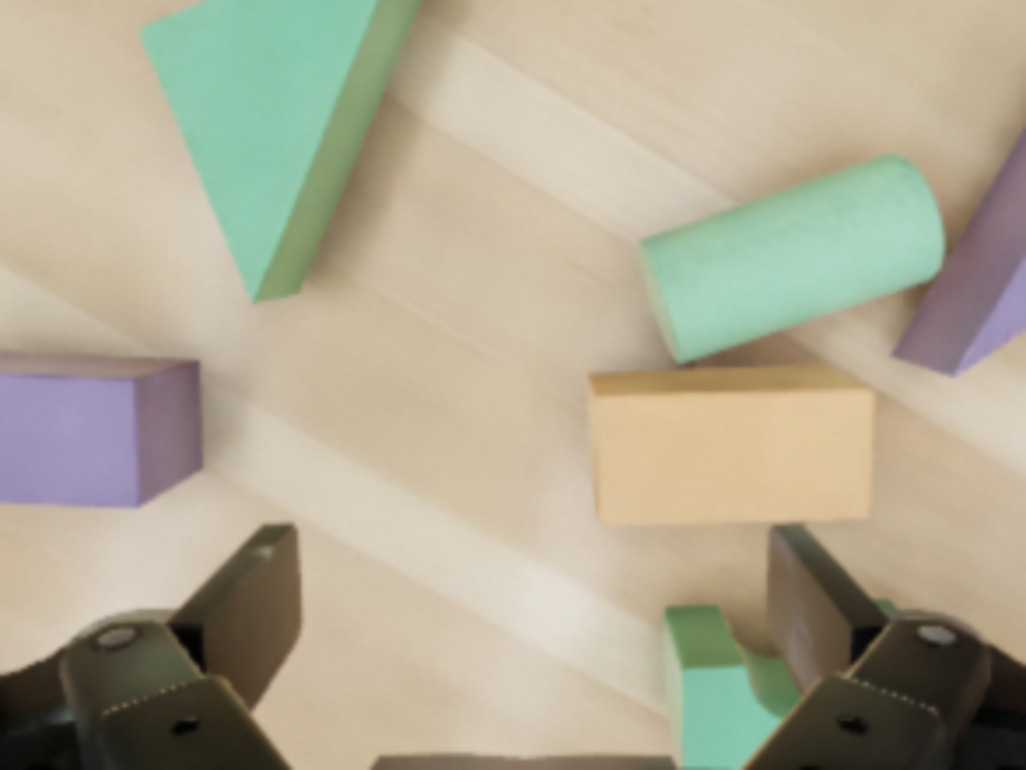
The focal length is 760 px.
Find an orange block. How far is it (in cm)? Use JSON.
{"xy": [810, 467], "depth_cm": 20.7}
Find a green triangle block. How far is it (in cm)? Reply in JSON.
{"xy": [253, 117], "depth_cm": 19.5}
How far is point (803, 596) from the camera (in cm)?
11.9
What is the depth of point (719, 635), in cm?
23.5
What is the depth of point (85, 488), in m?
0.21
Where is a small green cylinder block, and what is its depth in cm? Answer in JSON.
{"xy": [768, 281], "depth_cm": 19.9}
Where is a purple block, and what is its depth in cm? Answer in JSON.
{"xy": [124, 411], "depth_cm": 20.7}
